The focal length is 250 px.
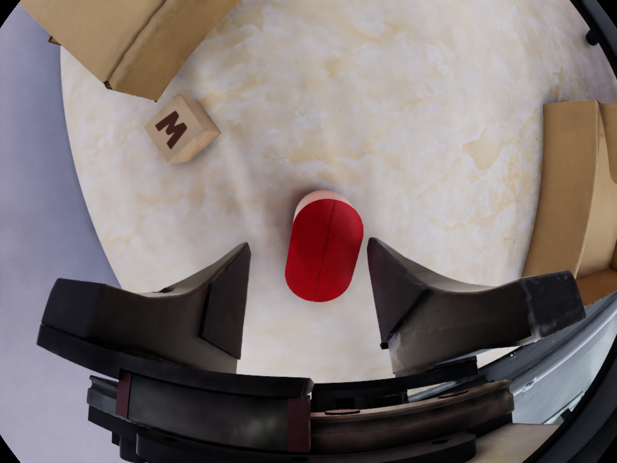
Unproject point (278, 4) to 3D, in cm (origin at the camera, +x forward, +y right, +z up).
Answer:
(12.4, -2.0, 15.4)

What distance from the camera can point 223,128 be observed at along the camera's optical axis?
15.1 cm

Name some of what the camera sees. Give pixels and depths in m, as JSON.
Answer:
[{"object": "red oval block", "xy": [315, 239], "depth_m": 0.139}, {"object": "wooden letter cube", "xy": [175, 125], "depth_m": 0.121}]

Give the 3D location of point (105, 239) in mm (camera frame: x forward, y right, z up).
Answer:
(175, -179, -7)

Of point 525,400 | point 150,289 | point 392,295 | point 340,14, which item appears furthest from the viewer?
point 525,400

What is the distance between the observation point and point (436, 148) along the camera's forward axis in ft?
0.51

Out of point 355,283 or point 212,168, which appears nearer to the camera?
point 212,168

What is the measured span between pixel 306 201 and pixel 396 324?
0.08 m

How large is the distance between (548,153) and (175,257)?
32.5cm

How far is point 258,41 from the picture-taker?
13.3 cm

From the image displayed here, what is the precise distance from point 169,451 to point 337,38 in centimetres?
19.6

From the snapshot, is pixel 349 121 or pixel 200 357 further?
pixel 349 121

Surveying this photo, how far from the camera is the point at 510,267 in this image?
184mm

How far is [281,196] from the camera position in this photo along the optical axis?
165 mm

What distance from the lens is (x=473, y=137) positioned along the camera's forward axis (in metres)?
0.15

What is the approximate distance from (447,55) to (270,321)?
247 mm

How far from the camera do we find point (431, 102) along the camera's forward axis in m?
0.14

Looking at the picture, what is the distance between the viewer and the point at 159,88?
8.3 centimetres
